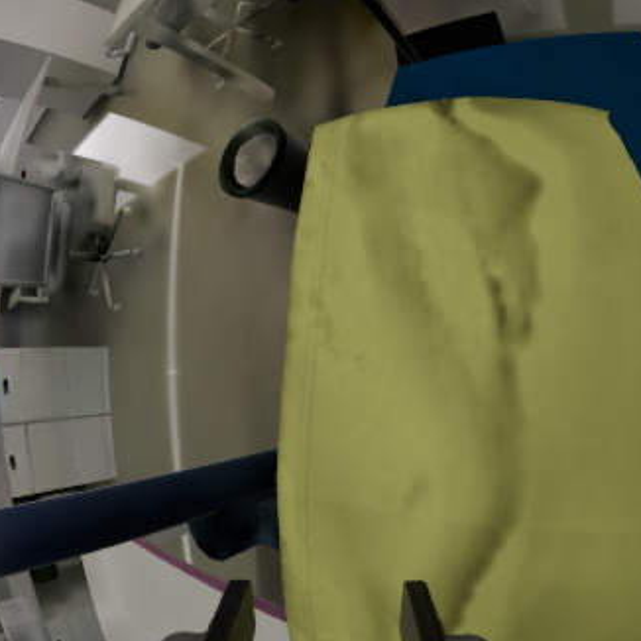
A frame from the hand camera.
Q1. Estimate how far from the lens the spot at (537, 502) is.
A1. ~13.0 centimeters.

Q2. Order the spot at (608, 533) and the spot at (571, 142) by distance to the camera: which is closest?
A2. The spot at (608, 533).

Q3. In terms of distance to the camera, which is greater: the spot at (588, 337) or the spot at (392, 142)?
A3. The spot at (392, 142).

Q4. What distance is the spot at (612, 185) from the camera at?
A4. ~13.3 centimeters.

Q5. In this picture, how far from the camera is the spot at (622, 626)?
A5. ~10.0 centimeters.

